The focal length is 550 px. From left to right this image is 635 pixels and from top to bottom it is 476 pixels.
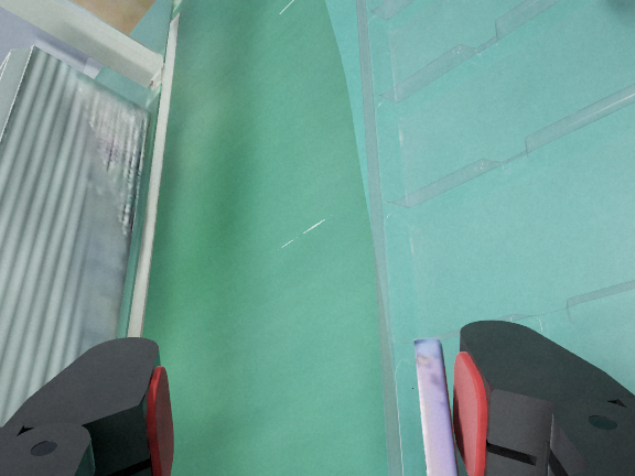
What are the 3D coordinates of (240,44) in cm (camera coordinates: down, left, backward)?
(-24.3, 9.7, -68.4)

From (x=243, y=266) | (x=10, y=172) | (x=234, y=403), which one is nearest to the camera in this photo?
(x=234, y=403)

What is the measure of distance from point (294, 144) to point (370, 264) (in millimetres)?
174

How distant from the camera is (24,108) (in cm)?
66.0

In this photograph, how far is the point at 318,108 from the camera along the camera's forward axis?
0.505 meters

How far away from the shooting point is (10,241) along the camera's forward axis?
0.579 meters

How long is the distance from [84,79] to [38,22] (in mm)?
113

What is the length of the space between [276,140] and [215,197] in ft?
0.324

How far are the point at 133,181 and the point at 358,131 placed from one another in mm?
417

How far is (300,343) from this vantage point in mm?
407

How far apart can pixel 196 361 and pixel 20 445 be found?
1.231 ft

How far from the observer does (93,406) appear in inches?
5.80

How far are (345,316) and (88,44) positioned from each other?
0.651m

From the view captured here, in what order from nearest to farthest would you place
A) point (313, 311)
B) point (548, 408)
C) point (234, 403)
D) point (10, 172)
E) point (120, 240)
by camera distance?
point (548, 408)
point (313, 311)
point (234, 403)
point (10, 172)
point (120, 240)

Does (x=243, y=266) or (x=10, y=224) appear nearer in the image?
(x=243, y=266)

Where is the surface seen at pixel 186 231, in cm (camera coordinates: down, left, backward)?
(-0.7, 14.6, -60.4)

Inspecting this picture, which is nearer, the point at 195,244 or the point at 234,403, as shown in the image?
the point at 234,403

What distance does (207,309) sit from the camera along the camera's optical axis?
20.28 inches

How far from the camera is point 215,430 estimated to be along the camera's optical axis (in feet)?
1.445

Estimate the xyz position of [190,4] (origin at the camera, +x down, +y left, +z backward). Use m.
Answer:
(-0.385, 0.210, -0.892)

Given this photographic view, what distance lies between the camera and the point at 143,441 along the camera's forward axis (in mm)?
151

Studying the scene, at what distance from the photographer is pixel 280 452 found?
381 millimetres

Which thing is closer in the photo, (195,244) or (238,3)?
(195,244)
